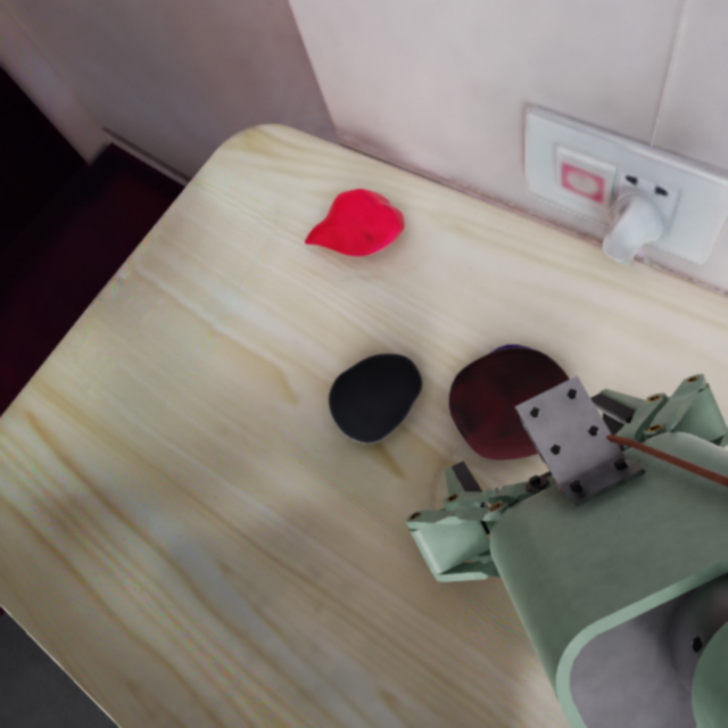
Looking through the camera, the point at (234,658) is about 16.0 inches away.
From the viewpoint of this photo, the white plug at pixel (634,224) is 15.0 inches away.
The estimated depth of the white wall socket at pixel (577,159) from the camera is 15.2 inches.
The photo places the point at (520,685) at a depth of 14.4 inches.
